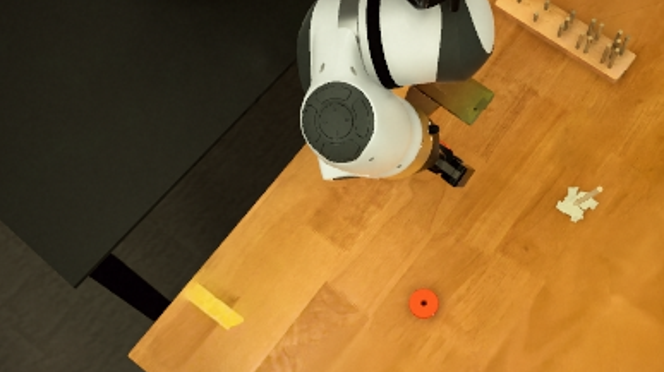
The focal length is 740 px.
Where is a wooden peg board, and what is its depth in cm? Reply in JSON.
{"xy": [558, 31], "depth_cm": 105.1}
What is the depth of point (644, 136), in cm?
101.0
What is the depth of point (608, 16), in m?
1.08
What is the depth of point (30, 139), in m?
1.07
